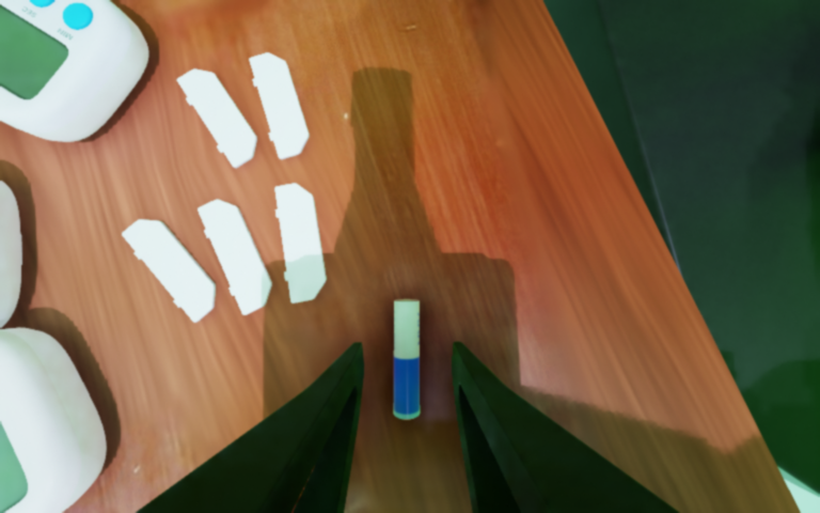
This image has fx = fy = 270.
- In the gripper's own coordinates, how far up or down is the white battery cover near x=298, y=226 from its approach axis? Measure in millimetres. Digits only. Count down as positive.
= -41
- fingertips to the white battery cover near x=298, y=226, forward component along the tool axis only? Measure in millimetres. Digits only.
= 33
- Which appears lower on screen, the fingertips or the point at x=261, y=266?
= the fingertips
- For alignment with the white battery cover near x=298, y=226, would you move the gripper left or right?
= left
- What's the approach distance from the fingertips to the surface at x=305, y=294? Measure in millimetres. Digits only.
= 19
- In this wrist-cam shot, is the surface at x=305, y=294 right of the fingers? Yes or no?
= no
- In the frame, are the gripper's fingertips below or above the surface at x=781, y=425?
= above
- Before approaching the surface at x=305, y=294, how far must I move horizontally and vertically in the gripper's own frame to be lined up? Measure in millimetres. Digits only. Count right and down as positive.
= (-43, -16)
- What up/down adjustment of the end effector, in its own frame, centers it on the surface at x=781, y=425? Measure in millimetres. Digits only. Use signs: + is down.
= 99
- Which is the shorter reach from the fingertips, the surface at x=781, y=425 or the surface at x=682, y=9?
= surface at x=781, y=425
